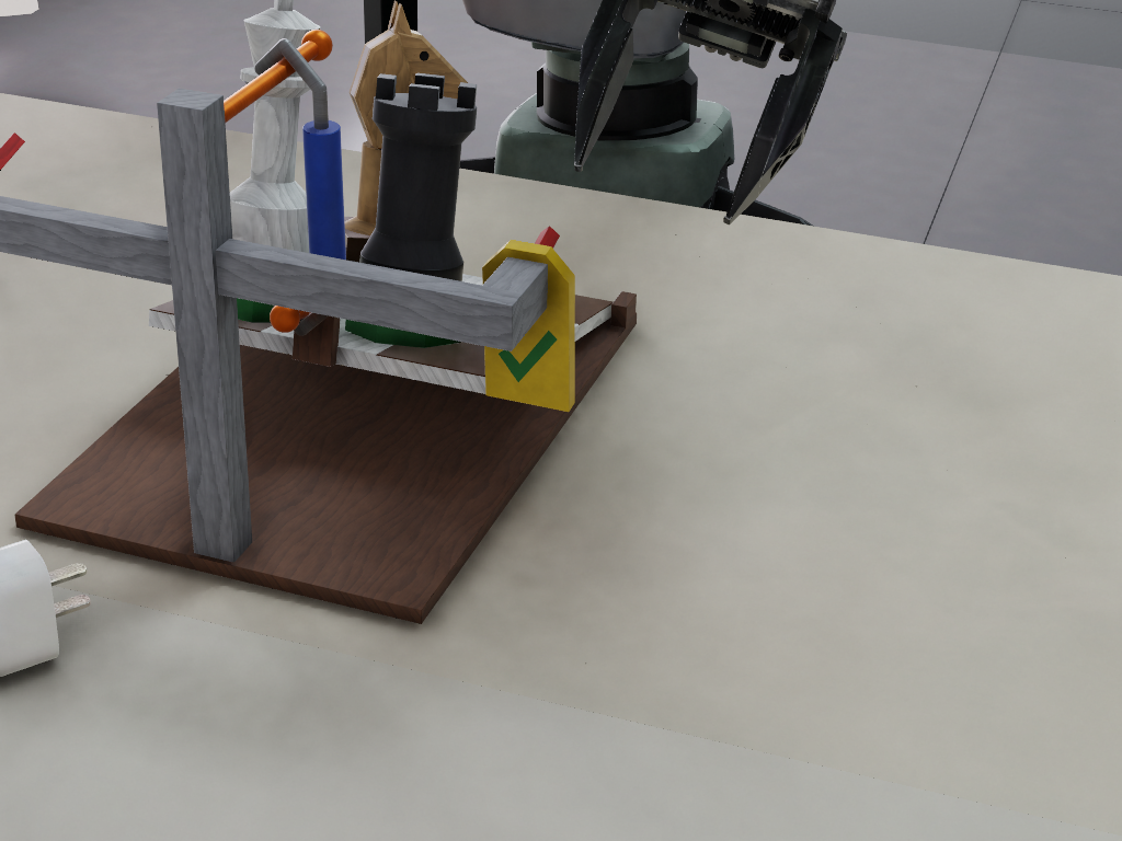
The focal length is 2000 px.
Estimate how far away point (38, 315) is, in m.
0.870
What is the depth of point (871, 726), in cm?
64.2
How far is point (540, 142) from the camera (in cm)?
116.5
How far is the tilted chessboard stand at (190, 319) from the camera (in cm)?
70.4
